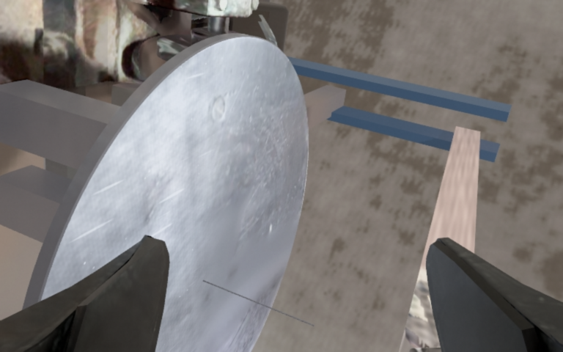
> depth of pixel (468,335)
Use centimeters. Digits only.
11.5
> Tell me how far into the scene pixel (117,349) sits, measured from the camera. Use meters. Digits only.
0.111
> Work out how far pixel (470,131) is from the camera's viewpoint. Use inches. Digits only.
34.9
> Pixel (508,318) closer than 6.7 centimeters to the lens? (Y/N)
N
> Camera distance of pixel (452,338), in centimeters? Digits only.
12.7
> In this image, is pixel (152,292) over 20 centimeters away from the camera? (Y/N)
N
